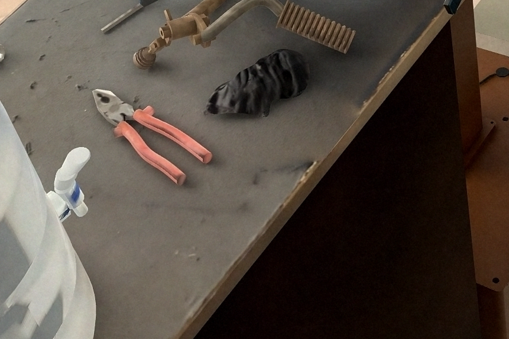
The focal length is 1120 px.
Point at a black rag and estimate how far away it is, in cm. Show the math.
Pixel: (240, 94)
Endpoints: (224, 113), (306, 59)
Span in the image = sqrt((306 - 224)^2 + (113 - 59)^2) = 98 px
True span: about 12.4 cm
Distance from the camera = focal length * true span / span in the image = 1120 * 12.4 / 98 = 141.7 cm
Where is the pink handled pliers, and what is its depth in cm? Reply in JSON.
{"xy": [118, 112], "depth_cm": 139.5}
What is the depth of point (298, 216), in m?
1.37
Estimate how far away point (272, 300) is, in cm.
138.3
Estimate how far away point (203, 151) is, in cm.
130.8
